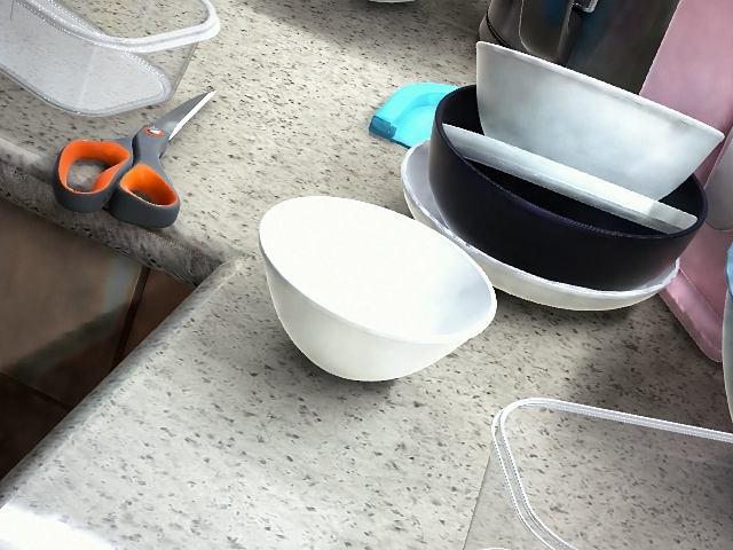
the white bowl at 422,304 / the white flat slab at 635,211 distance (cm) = 13
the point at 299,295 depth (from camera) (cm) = 107
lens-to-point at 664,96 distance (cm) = 137
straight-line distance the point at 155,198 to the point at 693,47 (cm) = 36
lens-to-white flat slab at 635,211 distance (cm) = 120
